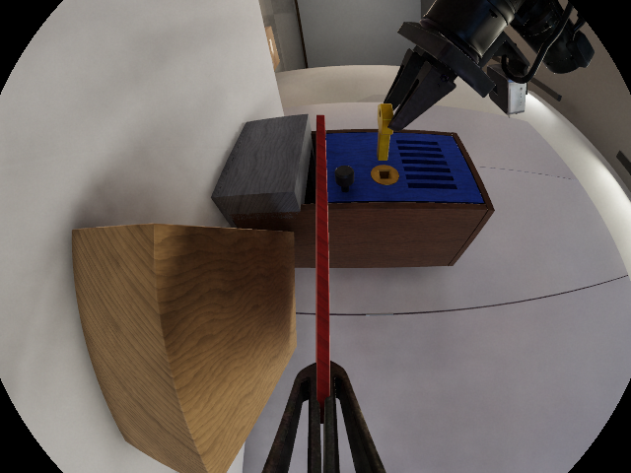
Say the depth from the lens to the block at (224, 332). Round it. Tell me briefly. Roughly 5 inches.
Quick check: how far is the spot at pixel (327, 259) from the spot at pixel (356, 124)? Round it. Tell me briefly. My estimate is 31 inches.
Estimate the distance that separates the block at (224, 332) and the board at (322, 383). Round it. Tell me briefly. Looks like 3 inches.
